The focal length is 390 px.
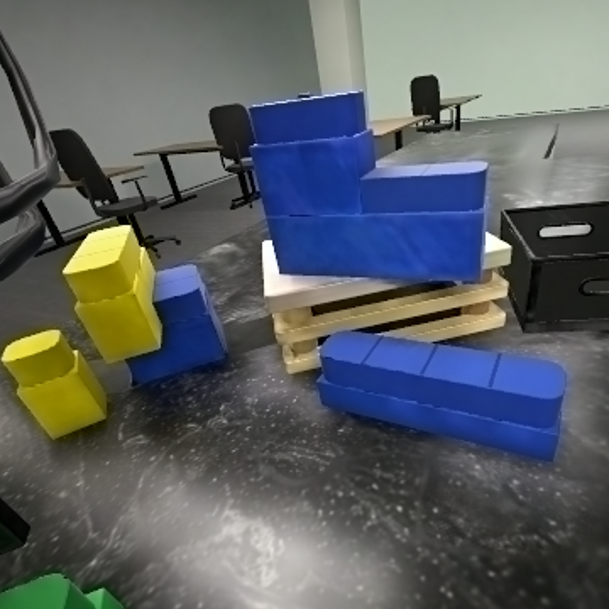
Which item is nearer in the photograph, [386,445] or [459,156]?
[386,445]

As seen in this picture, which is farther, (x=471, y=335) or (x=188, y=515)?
(x=471, y=335)

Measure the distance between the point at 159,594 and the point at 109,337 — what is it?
0.14m

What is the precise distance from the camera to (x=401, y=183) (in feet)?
0.67

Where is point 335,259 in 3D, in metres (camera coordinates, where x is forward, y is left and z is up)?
(0.240, -0.021, 0.026)

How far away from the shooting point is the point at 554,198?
500 millimetres

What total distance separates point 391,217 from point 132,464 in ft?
0.64

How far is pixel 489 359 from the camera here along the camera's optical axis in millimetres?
180

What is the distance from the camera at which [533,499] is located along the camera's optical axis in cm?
14.7

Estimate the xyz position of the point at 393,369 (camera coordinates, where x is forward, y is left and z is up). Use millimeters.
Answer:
(188, -46, -33)

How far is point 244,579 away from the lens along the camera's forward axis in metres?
0.15

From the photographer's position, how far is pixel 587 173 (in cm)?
58.1

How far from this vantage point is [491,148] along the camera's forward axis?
89.5 cm

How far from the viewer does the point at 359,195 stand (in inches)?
8.47

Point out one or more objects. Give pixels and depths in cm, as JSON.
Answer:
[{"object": "light wooden pallet", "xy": [315, 290], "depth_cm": 23.8}, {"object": "small yellow toy brick", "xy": [71, 384], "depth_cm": 24.6}, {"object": "blue long toy brick", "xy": [416, 398], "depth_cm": 18.8}]

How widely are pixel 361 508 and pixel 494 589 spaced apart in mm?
60

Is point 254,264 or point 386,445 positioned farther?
point 254,264

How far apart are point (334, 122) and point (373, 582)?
207mm
